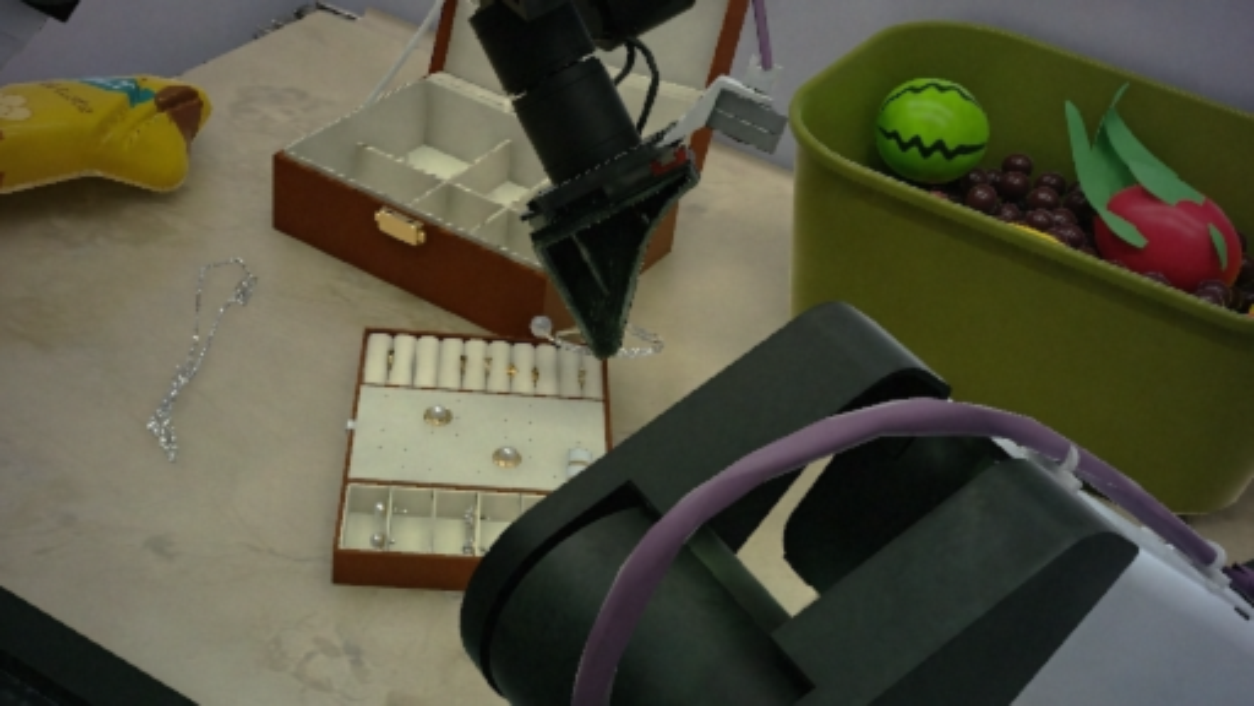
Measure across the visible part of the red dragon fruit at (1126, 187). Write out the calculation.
True size: about 15.2 cm
Edges: (1065, 104), (1198, 284)
Apparent size = sqrt((1198 - 1065)^2 + (284 - 104)^2) = 224 px
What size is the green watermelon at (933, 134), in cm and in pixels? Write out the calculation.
True size: about 7.6 cm
Edges: (891, 92), (969, 170)
Apparent size = sqrt((969 - 891)^2 + (170 - 92)^2) = 110 px
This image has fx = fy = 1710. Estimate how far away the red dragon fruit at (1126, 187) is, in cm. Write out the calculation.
Distance from the camera = focal length * true size / apparent size = 1710 * 15.2 / 224 = 116.0 cm
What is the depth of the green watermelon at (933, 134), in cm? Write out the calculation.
Distance from the camera = focal length * true size / apparent size = 1710 * 7.6 / 110 = 118.1 cm
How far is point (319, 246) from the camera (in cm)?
117.6
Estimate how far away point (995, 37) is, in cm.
120.8
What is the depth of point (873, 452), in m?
0.409
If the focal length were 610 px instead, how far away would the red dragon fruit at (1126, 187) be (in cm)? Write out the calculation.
Distance from the camera = focal length * true size / apparent size = 610 * 15.2 / 224 = 41.4 cm
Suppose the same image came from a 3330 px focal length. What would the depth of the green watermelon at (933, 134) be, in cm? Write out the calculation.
Distance from the camera = focal length * true size / apparent size = 3330 * 7.6 / 110 = 230.1 cm
